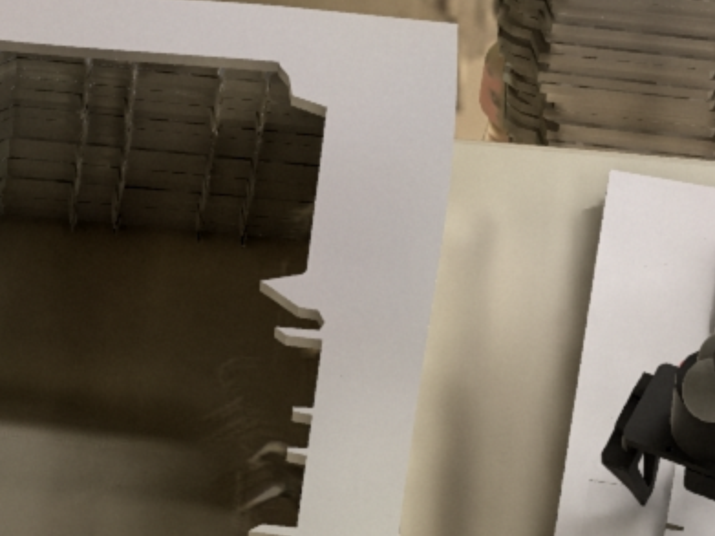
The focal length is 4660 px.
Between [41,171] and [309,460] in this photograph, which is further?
[41,171]

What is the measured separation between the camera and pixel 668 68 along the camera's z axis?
11.152 ft

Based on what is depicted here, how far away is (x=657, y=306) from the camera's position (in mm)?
3068

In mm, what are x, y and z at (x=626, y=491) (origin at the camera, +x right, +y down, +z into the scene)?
(172, 143, 2980)

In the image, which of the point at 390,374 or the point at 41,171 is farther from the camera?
the point at 41,171

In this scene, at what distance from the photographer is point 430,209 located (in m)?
2.89

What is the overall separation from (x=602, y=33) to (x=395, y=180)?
1.685 ft

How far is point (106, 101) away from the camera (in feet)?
9.86

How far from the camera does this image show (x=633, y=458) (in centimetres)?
290.1

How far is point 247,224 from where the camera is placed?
3102 millimetres

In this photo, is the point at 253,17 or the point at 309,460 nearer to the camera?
the point at 309,460

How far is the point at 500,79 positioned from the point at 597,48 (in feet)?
0.67

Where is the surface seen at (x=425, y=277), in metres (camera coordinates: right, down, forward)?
(0.041, 0.006, 2.858)

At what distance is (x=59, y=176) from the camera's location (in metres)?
3.07

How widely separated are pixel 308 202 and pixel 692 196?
0.26m

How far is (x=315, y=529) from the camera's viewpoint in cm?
274.4

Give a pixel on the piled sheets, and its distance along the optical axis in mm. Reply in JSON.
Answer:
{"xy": [562, 19], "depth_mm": 3371}

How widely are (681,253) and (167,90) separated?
0.37 meters
